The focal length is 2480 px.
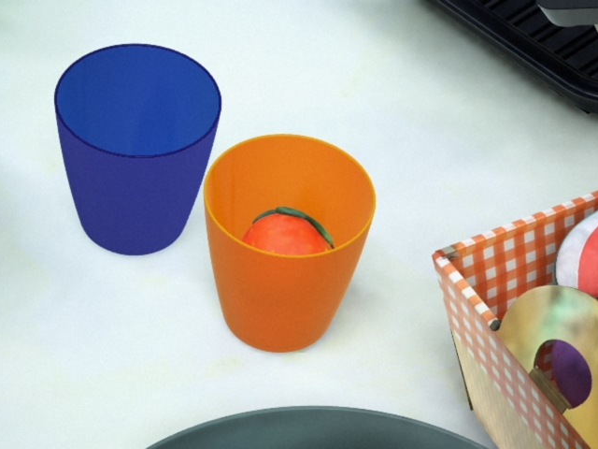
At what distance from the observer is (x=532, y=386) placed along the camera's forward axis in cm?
102.4

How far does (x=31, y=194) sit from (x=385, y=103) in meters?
0.194

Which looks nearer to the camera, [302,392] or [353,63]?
[302,392]

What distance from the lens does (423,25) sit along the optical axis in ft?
4.337

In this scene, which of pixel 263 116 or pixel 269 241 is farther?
pixel 263 116

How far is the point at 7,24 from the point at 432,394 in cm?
32.2

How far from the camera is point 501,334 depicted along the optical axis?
3.382 feet

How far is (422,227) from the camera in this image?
1.214m

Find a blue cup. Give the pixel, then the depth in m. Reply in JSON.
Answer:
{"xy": [141, 163], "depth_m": 1.120}

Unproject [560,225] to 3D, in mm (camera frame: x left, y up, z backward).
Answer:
(-115, -1, -1090)

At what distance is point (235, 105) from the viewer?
49.84 inches

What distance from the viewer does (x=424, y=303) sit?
3.865ft

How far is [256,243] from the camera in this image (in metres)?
1.128

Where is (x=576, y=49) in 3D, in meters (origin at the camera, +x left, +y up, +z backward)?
(-0.147, 0.093, -1.313)

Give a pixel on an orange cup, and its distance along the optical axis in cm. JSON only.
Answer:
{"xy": [285, 312], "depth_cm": 111.4}

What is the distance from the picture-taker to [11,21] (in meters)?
1.298

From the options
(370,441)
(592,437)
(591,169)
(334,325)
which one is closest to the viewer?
(592,437)

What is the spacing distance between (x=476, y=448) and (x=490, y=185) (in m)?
0.207

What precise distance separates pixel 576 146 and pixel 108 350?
0.911 ft
